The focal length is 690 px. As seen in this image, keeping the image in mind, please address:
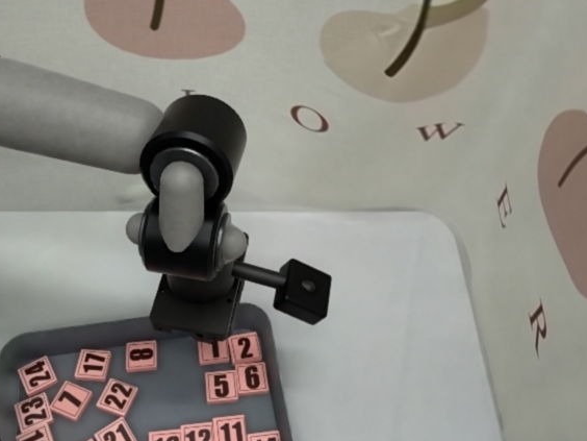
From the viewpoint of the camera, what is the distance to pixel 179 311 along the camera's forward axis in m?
0.559

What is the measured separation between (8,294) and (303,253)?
0.329 m

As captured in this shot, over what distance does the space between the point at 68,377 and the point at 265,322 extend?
20.4 cm

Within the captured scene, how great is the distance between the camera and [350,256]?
0.793 meters

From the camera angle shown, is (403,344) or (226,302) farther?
(403,344)

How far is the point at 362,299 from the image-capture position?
0.760m

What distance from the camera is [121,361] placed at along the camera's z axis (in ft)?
2.271

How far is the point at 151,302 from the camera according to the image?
741 mm

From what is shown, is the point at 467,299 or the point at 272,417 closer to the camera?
the point at 272,417

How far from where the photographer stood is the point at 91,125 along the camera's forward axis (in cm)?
44.0

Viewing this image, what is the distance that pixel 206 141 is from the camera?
43.3cm

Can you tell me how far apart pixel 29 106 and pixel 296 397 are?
394mm

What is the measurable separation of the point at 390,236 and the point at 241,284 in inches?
10.45

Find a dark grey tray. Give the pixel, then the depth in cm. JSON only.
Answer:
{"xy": [173, 409], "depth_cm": 66.5}

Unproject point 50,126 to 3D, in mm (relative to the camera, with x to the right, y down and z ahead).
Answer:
(-159, -61, 440)

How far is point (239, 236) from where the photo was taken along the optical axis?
0.477 metres

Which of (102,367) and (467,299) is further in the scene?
(467,299)

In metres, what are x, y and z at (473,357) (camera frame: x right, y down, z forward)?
(0.185, 0.141, 0.727)
